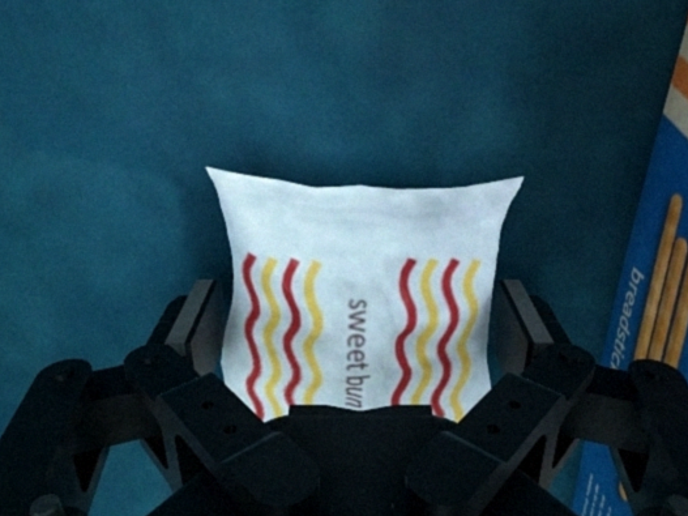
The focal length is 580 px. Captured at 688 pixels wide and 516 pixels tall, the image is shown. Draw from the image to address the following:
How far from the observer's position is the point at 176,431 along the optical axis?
0.118 metres

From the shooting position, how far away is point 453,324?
0.534 ft

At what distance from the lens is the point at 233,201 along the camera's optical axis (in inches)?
6.33

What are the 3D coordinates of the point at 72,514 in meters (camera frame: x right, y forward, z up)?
(-0.050, 0.109, -0.048)

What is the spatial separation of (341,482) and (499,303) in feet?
0.286

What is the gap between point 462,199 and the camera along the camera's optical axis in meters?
0.158

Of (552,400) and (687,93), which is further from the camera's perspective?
(687,93)

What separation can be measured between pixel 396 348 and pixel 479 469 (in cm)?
6.9

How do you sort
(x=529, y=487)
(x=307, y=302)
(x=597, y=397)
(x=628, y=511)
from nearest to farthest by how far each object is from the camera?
(x=529, y=487) < (x=597, y=397) < (x=307, y=302) < (x=628, y=511)

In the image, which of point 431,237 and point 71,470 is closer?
point 71,470

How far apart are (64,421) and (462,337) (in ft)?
0.336

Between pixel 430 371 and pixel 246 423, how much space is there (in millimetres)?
73

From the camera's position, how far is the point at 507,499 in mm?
103

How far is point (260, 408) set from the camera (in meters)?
0.180

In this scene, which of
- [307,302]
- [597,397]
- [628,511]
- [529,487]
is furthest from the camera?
[628,511]

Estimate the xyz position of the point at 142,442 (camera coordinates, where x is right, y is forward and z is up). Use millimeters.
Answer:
(-50, 145, -45)

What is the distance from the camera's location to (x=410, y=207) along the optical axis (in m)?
0.161

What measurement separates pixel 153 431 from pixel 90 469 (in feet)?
0.051

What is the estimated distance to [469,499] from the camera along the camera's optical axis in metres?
0.093

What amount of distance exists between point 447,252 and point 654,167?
0.068 m

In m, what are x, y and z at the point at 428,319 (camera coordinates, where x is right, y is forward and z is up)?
(0.024, 0.162, -0.017)

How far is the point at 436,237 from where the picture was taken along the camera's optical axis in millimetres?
159

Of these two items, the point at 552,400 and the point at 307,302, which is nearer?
the point at 552,400
